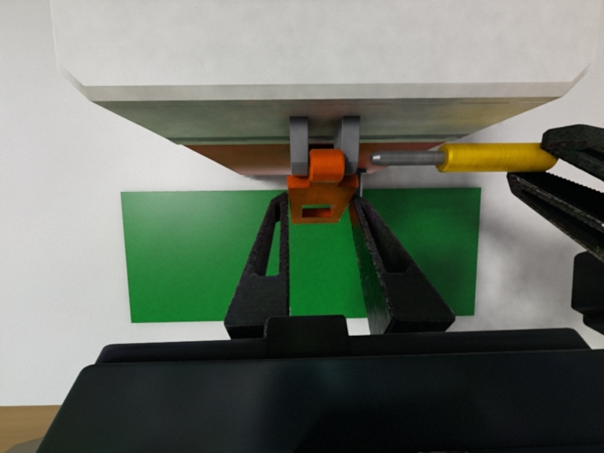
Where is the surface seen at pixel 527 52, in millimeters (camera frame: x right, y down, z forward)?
(66, -51, 71)

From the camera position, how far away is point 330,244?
27.3 cm

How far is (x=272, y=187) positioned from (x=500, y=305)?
0.304m

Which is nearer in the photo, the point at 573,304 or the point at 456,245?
the point at 573,304

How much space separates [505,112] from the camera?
0.289 feet

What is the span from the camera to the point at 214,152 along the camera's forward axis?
0.489 ft

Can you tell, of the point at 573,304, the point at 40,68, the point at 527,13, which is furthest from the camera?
the point at 40,68

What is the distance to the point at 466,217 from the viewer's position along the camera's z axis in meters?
0.273

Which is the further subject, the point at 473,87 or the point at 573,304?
the point at 573,304

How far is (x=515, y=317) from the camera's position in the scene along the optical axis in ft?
0.950

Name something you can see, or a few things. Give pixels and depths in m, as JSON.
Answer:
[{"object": "pin", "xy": [522, 160], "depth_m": 0.097}, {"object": "latch", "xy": [330, 163], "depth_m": 0.085}]

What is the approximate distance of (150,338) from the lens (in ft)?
0.929

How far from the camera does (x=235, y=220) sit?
0.880 feet

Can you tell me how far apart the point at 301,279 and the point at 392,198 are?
0.138m

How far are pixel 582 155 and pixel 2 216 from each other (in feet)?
1.548

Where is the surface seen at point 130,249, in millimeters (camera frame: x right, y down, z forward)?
(-192, 26, 269)

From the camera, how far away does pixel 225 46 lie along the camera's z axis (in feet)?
0.226

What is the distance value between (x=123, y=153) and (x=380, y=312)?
0.308 meters
